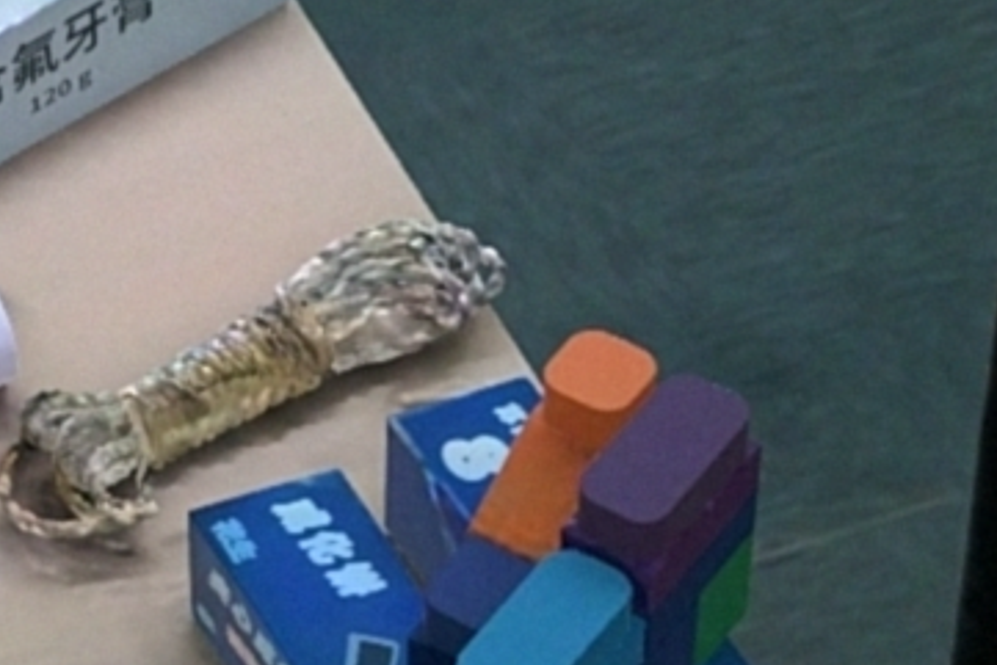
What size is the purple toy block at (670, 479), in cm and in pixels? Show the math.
Physical span ≈ 6.6 cm
Opposite edges: (600, 562), (740, 397)
Span in pixels = √((740 − 600)² + (562 − 397)²) = 216 px
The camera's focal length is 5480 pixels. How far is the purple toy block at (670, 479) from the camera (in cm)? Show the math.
Distance from the camera = focal length × physical span / span in pixels = 5480 × 6.6 / 216 = 167.4 cm
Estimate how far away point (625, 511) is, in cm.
158.0
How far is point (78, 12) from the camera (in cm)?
188.0
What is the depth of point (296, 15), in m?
1.947
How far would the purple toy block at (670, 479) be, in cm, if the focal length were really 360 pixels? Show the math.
Distance from the camera = focal length × physical span / span in pixels = 360 × 6.6 / 216 = 11.0 cm
